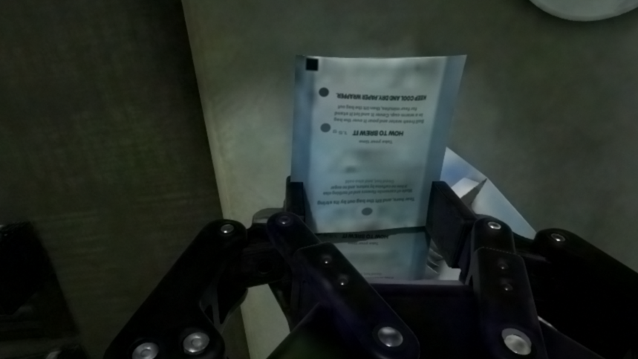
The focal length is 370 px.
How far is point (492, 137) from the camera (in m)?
0.294
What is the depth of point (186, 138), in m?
0.739
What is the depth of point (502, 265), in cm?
9.6
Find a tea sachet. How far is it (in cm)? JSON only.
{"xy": [378, 125], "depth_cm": 14.9}
